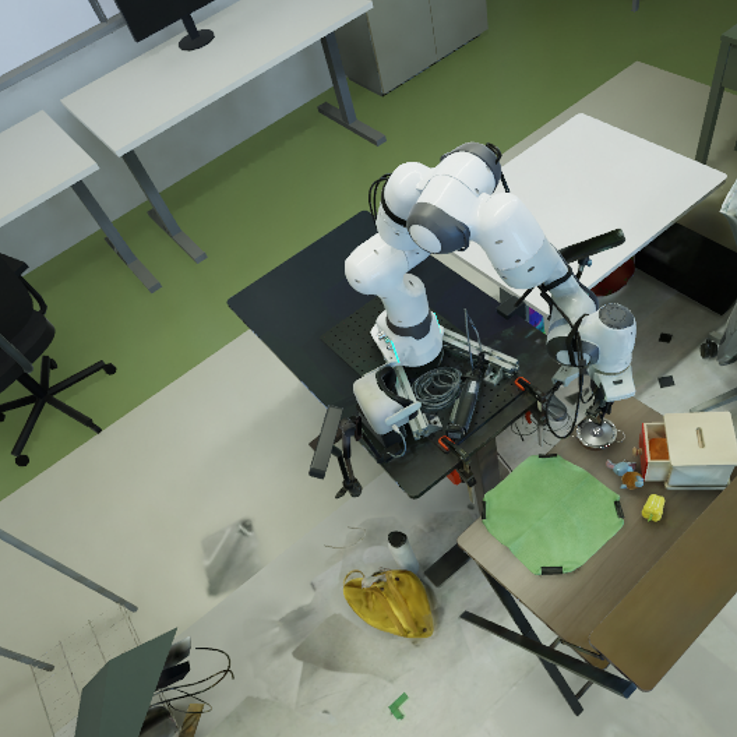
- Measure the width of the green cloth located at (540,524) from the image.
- The green cloth located at (540,524): about 1.0 ft.
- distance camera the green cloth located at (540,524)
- The depth is 5.0 ft.
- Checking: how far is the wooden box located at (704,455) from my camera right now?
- The wooden box located at (704,455) sits about 4.7 ft away.
